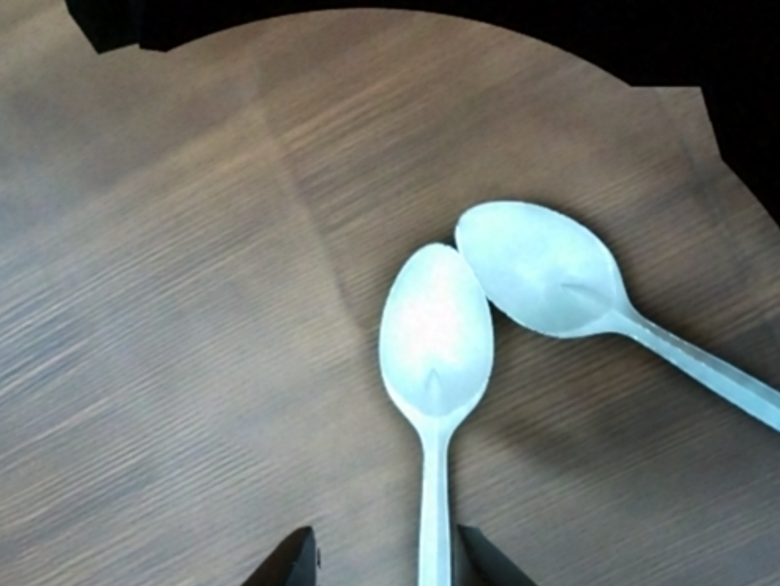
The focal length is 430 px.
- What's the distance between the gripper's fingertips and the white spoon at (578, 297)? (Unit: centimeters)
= 10.0
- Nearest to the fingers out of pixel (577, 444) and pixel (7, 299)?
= pixel (577, 444)
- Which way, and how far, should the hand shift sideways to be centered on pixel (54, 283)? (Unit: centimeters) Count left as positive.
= +11.8
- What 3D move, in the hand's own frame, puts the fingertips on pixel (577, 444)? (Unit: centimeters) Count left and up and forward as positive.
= [-7.0, -1.1, +6.2]
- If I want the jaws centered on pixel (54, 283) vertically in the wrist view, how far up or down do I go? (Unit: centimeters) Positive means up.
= +4.6
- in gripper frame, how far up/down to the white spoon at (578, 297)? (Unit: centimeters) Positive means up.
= +4.2
